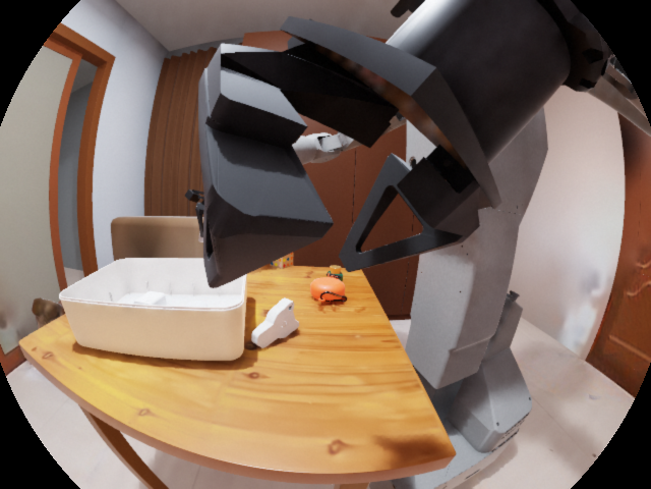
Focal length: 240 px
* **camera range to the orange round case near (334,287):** 50.8 cm
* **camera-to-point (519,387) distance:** 46.6 cm
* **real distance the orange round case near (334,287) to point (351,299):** 6.1 cm
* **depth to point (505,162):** 35.8 cm
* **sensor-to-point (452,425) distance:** 53.2 cm
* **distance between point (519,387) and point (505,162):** 65.8 cm
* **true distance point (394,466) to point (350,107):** 26.2 cm
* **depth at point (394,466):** 14.2 cm
